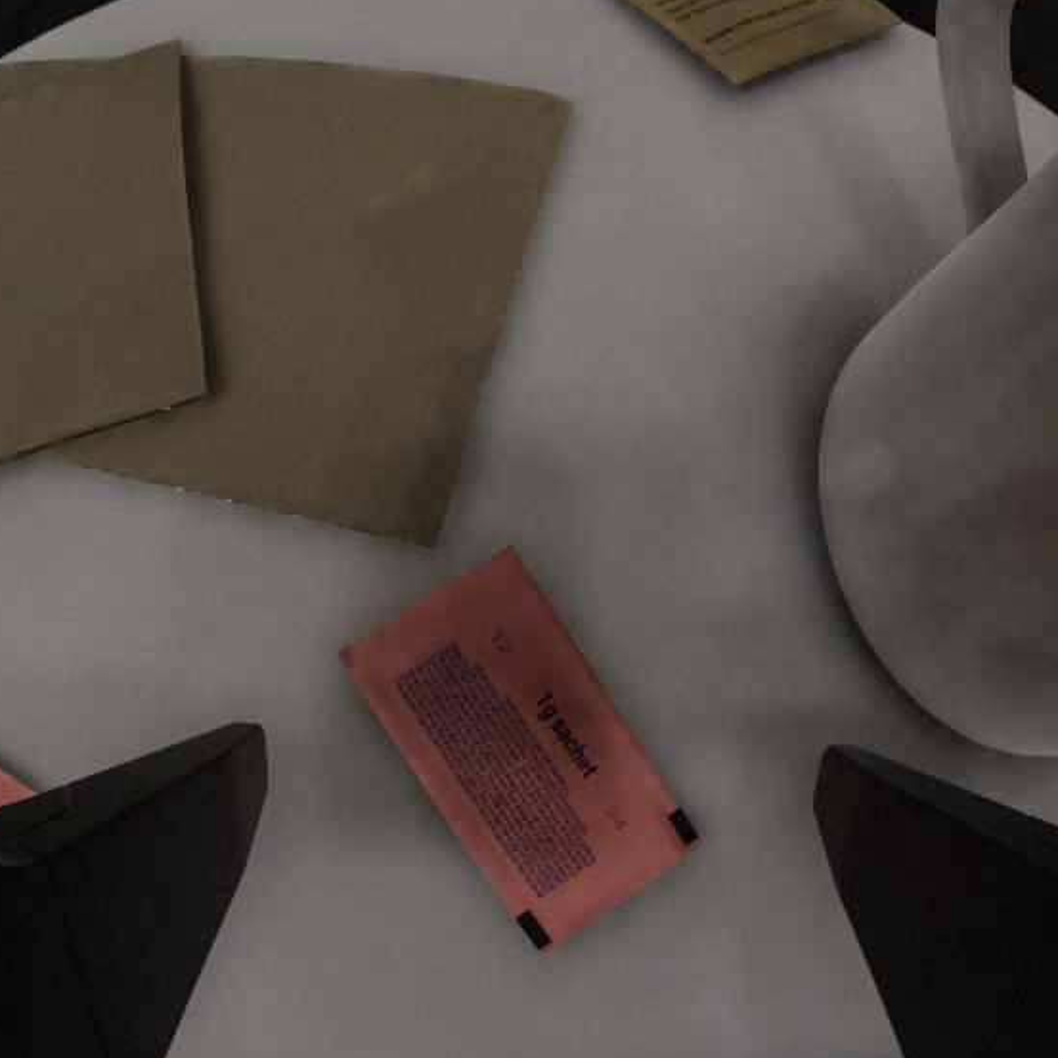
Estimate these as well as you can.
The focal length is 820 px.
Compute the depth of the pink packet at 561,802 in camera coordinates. Roughly 13.4 cm.
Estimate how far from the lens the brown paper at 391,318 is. Roughly 15.0 cm.
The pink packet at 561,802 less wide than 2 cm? No.
